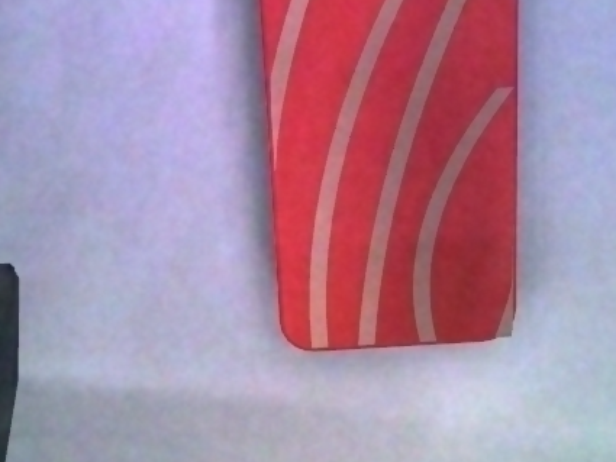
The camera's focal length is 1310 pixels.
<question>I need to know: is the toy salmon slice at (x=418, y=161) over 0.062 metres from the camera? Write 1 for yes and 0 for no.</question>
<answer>1</answer>
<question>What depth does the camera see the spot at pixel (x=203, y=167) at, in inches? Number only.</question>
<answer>6.0</answer>
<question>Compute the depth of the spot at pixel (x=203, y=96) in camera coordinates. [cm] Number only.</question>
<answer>14.8</answer>
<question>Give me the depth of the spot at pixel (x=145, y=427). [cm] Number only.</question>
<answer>16.5</answer>
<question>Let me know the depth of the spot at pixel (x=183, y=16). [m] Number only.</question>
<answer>0.145</answer>
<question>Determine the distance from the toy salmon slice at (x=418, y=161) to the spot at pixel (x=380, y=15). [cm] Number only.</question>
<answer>1.7</answer>
